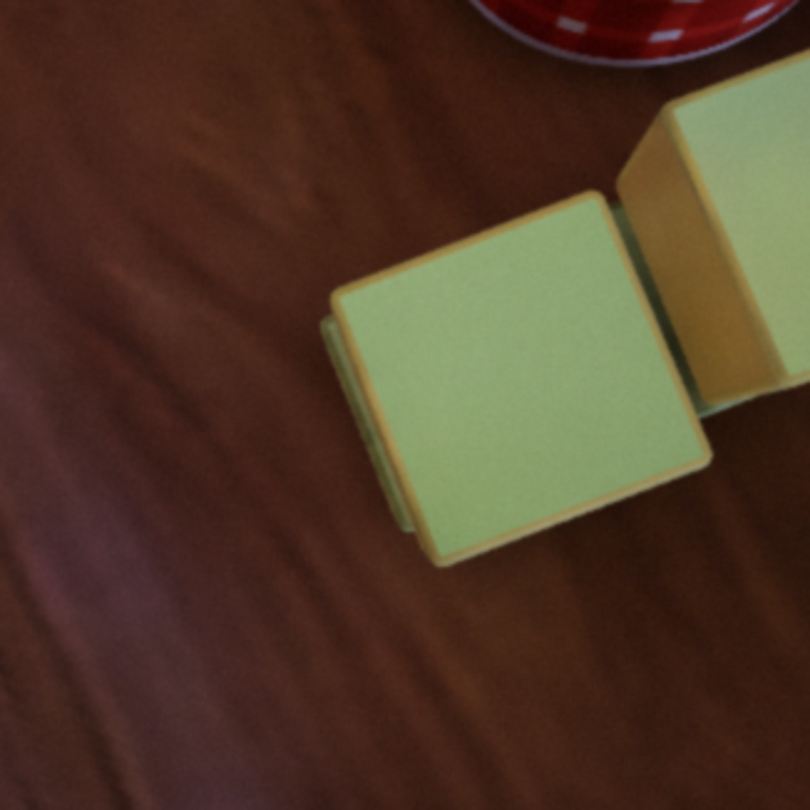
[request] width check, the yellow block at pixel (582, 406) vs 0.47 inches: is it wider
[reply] yep
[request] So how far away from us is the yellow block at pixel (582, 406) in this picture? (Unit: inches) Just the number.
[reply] 4.6
